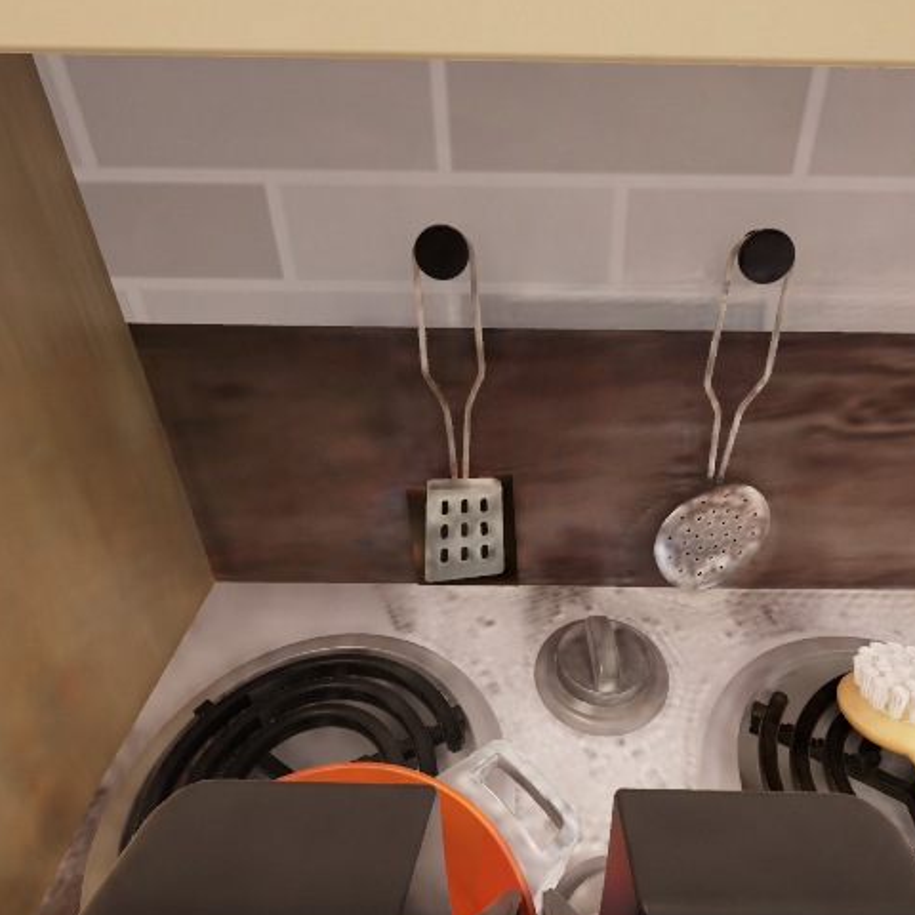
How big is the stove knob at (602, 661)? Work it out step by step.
True span ≈ 3.7 cm
Opposite edges: (554, 661), (648, 661)
Span in pixels = 648 - 554 = 94 px
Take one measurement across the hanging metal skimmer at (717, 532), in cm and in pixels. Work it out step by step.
True span ≈ 5.3 cm
Opposite edges: (659, 571), (766, 500)
Span in pixels = √((766 - 659)² + (571 - 500)²) = 128 px
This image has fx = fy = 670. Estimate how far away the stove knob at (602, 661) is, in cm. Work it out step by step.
Distance from the camera = focal length · true span / span in pixels = 670 · 3.7 / 94 = 26.4 cm
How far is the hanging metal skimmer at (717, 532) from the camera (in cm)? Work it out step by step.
Distance from the camera = focal length · true span / span in pixels = 670 · 5.3 / 128 = 27.7 cm
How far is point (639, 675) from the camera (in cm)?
26.3
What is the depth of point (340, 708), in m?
0.242
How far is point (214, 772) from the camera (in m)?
0.227
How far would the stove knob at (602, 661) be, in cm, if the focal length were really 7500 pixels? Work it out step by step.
Distance from the camera = focal length · true span / span in pixels = 7500 · 3.7 / 94 = 295.2 cm
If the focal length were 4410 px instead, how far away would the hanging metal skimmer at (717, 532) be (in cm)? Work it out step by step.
Distance from the camera = focal length · true span / span in pixels = 4410 · 5.3 / 128 = 182.6 cm
